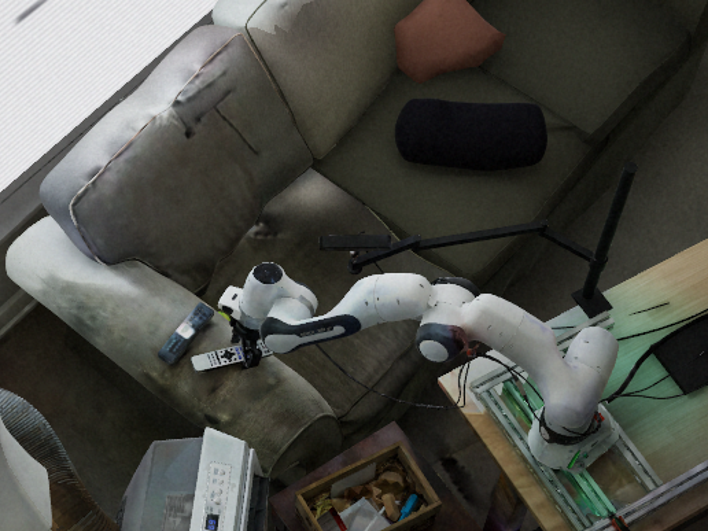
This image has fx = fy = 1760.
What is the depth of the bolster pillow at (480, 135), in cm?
493.3
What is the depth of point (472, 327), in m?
3.914
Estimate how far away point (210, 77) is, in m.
4.637
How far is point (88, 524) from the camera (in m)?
4.273
